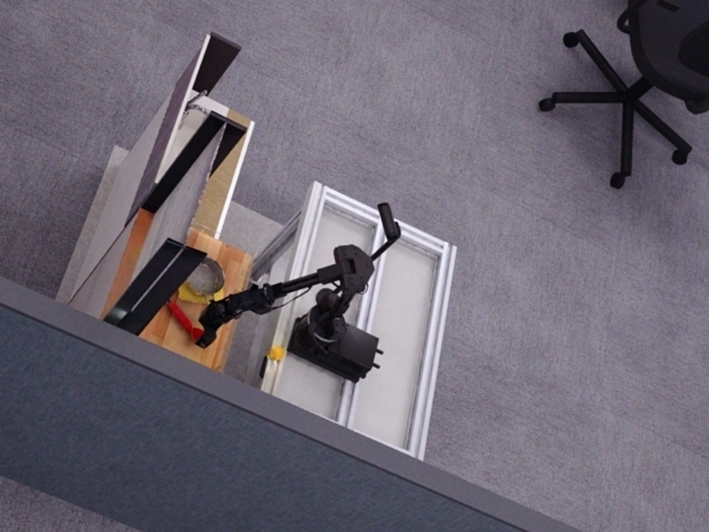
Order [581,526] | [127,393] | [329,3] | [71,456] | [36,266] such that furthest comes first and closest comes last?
1. [329,3]
2. [581,526]
3. [36,266]
4. [71,456]
5. [127,393]

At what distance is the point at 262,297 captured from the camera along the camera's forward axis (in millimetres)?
2919

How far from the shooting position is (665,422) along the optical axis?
14.692 feet

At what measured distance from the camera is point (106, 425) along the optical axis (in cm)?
301.0

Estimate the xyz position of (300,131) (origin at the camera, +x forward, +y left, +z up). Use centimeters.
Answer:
(428.5, 16.7, 41.7)

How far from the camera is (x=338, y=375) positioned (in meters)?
3.258

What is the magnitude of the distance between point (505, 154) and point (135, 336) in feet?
7.201

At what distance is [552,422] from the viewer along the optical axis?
4.252 m

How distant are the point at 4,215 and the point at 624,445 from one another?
203.8 cm

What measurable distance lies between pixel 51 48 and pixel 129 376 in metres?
1.505

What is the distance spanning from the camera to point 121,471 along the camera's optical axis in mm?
3189

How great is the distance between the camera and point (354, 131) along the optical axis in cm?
439.3

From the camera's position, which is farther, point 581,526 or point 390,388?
point 581,526

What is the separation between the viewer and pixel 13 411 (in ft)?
9.980

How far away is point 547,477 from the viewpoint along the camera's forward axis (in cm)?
414.6

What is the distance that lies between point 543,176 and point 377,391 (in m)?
1.615

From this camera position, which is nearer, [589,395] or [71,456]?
[71,456]

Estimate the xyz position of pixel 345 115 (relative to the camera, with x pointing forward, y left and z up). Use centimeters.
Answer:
(440.5, 2.8, 48.2)

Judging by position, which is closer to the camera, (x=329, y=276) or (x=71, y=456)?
(x=329, y=276)

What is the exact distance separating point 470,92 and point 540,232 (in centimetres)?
55.0

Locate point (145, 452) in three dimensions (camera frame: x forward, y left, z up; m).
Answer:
(3.083, 0.470, -0.418)

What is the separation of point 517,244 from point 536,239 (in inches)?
3.40

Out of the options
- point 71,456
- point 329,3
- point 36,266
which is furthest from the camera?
point 329,3
